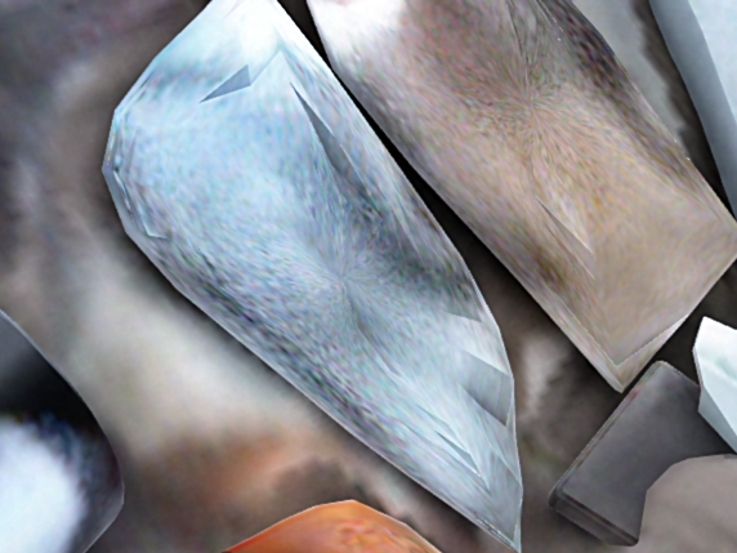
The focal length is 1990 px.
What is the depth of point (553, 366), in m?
0.291
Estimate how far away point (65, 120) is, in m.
0.285
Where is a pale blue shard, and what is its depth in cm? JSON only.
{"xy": [300, 214], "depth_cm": 27.8}
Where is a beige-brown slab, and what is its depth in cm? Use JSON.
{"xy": [603, 245], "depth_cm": 28.3}
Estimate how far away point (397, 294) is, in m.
0.277
